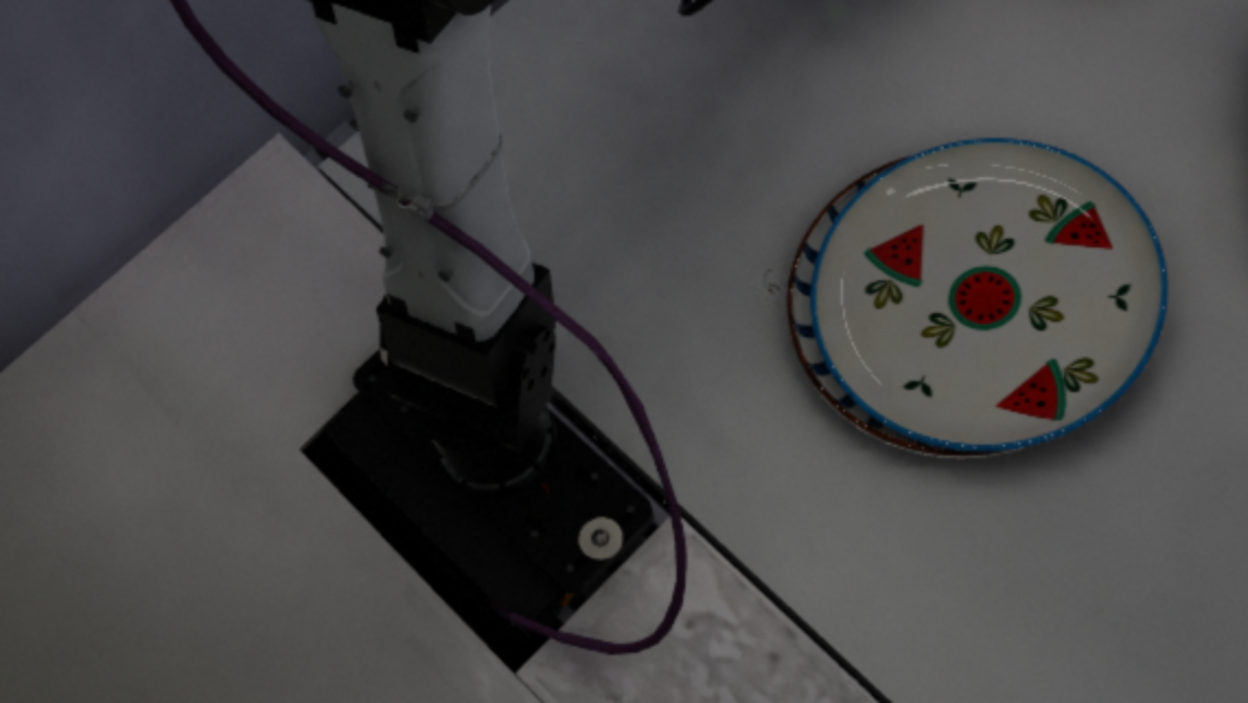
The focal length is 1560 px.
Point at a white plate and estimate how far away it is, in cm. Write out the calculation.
Location: (1034, 287)
Edges: (810, 294), (1166, 294)
Apparent span = 1166 - 810 = 356 px
True span ≈ 20.2 cm
Depth = focal length * true span / apparent span = 1560 * 20.2 / 356 = 88.5 cm
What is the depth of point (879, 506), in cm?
89.4
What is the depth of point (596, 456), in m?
0.899
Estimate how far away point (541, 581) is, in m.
0.885
